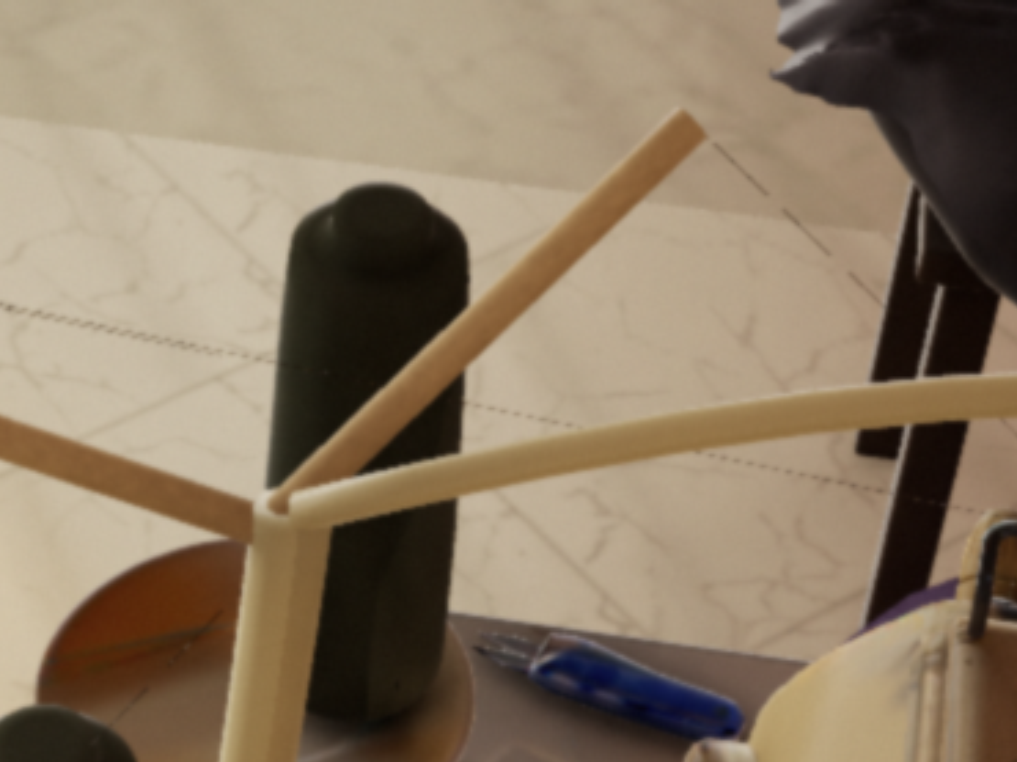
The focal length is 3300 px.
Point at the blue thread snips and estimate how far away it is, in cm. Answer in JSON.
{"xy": [644, 691], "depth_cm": 124.1}
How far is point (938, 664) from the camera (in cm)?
100.7
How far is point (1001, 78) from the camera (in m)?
1.857
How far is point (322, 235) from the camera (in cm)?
84.1
